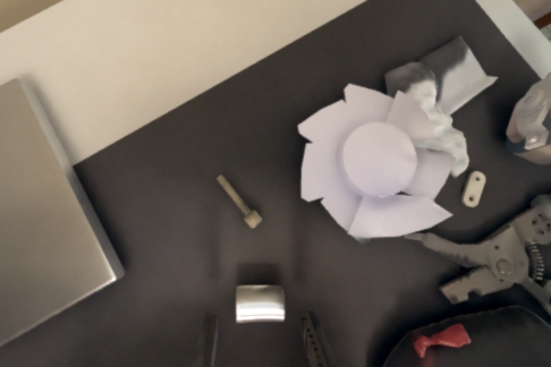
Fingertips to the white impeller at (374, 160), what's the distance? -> Approx. 11.2 cm
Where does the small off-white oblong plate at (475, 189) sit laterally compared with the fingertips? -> 14.8 cm right
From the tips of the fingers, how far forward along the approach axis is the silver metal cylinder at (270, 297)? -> Approx. 1.1 cm
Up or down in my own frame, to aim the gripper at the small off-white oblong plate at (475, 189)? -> Up
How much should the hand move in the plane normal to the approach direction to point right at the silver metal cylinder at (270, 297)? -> 0.7 cm right, then 0.8 cm up
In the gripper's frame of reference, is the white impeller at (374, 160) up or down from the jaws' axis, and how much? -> 8.8 cm up
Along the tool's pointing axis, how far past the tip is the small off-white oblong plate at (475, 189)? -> Approx. 3.8 cm
